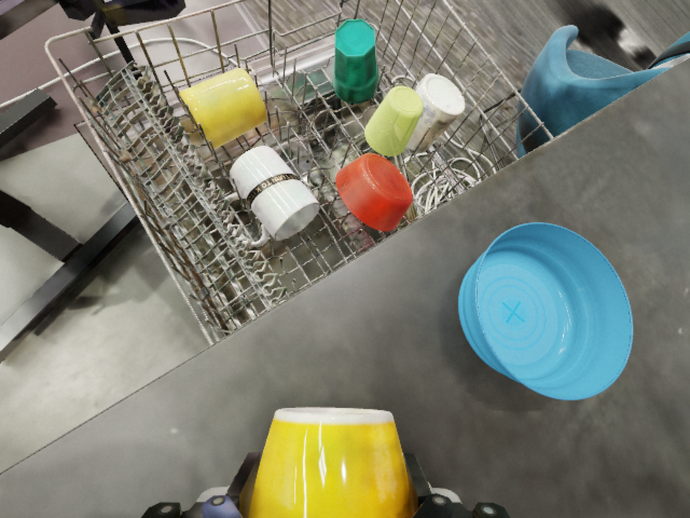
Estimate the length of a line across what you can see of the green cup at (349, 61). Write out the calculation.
Real size ~ 7.0 cm
Opposite edges: (334, 61), (377, 61)
Apparent size = 377 - 334 = 43 px
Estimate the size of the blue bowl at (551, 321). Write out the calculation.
Real size ~ 12.4 cm
Opposite edges: (472, 266), (629, 353)
Apparent size = sqrt((629 - 472)**2 + (353 - 266)**2) = 179 px
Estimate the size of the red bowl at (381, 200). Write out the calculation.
Real size ~ 10.7 cm
Opposite edges: (348, 164), (402, 217)
Apparent size = sqrt((402 - 348)**2 + (217 - 164)**2) = 76 px
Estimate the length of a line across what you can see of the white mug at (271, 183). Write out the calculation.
Real size ~ 13.8 cm
Opposite edges: (260, 146), (288, 237)
Apparent size = sqrt((288 - 260)**2 + (237 - 146)**2) = 95 px
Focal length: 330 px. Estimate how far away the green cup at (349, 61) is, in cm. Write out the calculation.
Distance = focal length * real size / apparent size = 330 * 7.0 / 43 = 53.7 cm
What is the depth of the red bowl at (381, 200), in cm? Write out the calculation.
Distance = focal length * real size / apparent size = 330 * 10.7 / 76 = 46.5 cm
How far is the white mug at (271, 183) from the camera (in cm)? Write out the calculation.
Distance = focal length * real size / apparent size = 330 * 13.8 / 95 = 47.9 cm
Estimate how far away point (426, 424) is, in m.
0.237
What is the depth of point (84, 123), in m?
0.541
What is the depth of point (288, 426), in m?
0.157
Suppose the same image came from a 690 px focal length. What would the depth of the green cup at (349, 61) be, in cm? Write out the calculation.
Distance = focal length * real size / apparent size = 690 * 7.0 / 43 = 112.3 cm
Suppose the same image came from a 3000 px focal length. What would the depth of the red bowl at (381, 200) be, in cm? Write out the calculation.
Distance = focal length * real size / apparent size = 3000 * 10.7 / 76 = 422.4 cm
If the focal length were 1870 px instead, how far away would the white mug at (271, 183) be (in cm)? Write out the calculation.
Distance = focal length * real size / apparent size = 1870 * 13.8 / 95 = 271.6 cm
